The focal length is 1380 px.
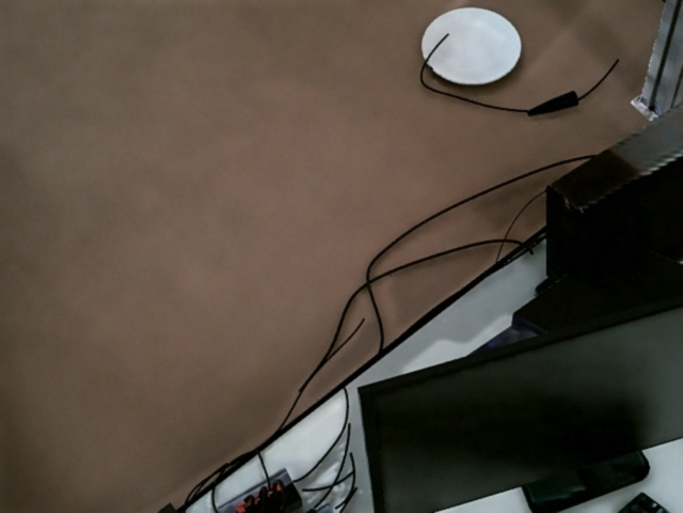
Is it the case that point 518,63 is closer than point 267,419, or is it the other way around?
point 267,419

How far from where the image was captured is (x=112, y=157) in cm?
188.4

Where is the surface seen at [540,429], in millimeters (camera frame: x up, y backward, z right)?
(-169, -1354, 196)

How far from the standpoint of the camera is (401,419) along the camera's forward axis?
4.060 ft

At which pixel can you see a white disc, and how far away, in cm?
(472, 57), 194.9 cm

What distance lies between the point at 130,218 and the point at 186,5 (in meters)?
0.376

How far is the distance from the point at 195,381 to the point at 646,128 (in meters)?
0.635

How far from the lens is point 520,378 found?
1240mm

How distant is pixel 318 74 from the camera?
6.390 ft

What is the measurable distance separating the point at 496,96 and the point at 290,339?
46.9cm

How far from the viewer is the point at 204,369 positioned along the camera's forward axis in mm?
1708

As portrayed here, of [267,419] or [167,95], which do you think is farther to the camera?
[167,95]

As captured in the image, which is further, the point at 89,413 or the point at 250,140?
the point at 250,140

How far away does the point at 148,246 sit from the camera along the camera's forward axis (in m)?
1.806

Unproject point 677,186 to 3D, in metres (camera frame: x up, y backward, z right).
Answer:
(0.085, -1.684, 0.410)

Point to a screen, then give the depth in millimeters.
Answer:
(587, 398), 1323 millimeters

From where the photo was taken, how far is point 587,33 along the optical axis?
1970 mm

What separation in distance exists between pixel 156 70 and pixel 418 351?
0.581 metres

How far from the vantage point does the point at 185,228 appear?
5.967ft
